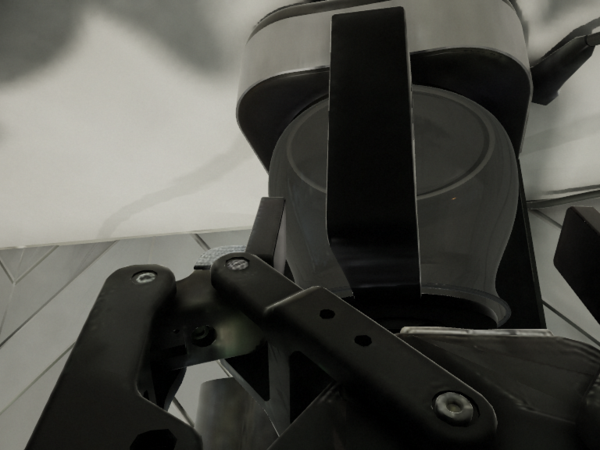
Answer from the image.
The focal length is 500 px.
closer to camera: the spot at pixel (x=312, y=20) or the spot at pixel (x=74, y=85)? The spot at pixel (x=312, y=20).
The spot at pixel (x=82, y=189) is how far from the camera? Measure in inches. I'd say 16.6 inches.
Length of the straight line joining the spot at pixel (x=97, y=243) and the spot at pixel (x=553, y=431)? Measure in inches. Close to 19.8 inches.
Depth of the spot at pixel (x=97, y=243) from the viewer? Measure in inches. Estimated at 20.3 inches.
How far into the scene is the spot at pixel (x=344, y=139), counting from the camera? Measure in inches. Roughly 5.9 inches.
